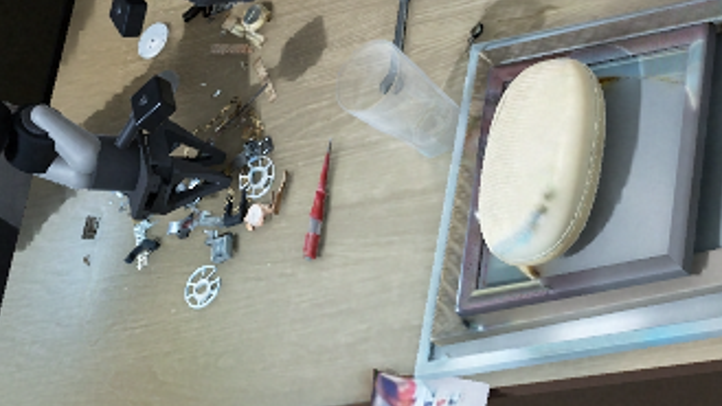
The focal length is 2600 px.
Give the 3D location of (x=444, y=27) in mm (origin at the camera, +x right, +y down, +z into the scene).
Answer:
(83, -175, 2599)

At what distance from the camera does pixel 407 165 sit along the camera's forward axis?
8.354 ft

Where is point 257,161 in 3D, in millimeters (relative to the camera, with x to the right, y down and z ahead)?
(-106, -43, 2685)

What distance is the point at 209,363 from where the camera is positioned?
2.599m

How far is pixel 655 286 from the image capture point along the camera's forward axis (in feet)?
7.412

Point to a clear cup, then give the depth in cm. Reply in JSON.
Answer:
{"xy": [422, 119], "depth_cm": 247.4}

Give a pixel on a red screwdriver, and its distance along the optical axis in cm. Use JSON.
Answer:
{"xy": [314, 224], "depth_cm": 257.4}

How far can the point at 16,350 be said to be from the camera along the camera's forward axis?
2.794 meters

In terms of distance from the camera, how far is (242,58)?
2.772 m

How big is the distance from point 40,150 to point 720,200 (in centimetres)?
72.6

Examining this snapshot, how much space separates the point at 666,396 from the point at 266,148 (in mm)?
508

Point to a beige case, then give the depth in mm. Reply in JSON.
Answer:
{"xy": [545, 185], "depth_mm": 2305}

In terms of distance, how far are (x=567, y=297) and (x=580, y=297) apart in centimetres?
1.2

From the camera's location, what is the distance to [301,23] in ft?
8.980

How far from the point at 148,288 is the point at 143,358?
3.23 inches

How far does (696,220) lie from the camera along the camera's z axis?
2273 mm

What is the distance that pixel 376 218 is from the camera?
2.541 m
